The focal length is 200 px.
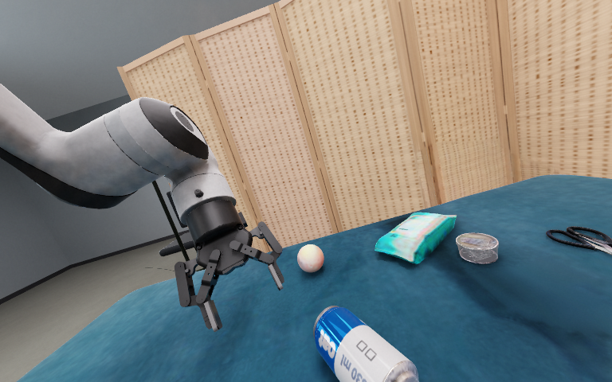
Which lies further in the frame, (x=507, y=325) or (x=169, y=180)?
(x=169, y=180)

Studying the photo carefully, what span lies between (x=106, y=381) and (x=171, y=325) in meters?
0.11

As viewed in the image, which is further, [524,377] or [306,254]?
[306,254]

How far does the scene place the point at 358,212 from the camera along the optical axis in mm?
1196

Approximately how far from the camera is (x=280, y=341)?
31.8cm

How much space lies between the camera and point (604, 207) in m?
0.40

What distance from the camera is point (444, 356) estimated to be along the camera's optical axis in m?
0.24

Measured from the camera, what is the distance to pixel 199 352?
343mm

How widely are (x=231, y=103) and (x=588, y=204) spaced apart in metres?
1.35

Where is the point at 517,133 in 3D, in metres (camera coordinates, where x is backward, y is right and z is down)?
(-1.050, 1.120, -0.306)

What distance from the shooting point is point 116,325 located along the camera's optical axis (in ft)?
1.62

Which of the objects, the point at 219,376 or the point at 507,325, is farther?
the point at 219,376

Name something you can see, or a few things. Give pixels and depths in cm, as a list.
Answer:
- cream ball [306,259]: 44.6 cm
- small round container [482,258]: 34.7 cm
- green wet wipes pack [426,232]: 43.0 cm
- black handled scissors [606,247]: 30.6 cm

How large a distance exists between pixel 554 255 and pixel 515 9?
123.5 cm

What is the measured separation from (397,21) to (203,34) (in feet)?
3.17

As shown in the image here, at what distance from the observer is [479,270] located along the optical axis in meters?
0.34

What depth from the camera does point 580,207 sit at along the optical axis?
0.42 m

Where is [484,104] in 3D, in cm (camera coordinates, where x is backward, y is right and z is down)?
(-103.8, 93.6, -45.2)
